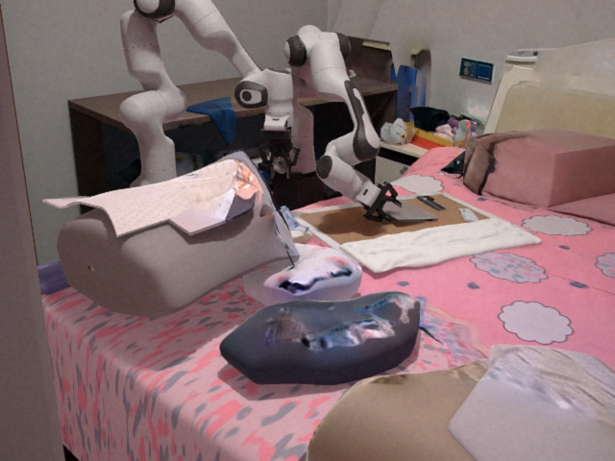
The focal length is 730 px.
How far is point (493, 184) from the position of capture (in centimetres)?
261.0

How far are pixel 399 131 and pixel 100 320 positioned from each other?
1.895m

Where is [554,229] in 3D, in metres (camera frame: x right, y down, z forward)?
(0.810, -0.005, 2.381)

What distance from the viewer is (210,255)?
165.2 centimetres

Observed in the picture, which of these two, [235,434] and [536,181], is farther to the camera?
[536,181]

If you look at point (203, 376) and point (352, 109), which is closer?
point (203, 376)

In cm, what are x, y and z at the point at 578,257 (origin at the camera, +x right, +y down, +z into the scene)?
(79.6, 8.1, 214.0)

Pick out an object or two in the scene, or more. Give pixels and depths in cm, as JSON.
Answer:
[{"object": "pink bag", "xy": [533, 164], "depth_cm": 250.3}, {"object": "gray bag", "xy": [169, 270], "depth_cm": 155.3}, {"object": "long white cloth", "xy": [447, 245], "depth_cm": 217.1}, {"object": "dark gray cloth", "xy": [380, 344], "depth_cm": 152.8}]

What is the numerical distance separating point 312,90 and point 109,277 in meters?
1.291

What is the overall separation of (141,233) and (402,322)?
0.608 meters

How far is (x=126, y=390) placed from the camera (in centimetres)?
159.9

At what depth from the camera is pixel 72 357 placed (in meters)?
1.770

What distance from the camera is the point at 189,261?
1.603 metres

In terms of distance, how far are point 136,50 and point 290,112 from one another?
0.503 metres

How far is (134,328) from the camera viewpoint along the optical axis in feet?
5.678

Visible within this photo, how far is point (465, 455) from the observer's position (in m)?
1.055

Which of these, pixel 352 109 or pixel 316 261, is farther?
pixel 352 109

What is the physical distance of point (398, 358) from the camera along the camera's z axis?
1.554 metres
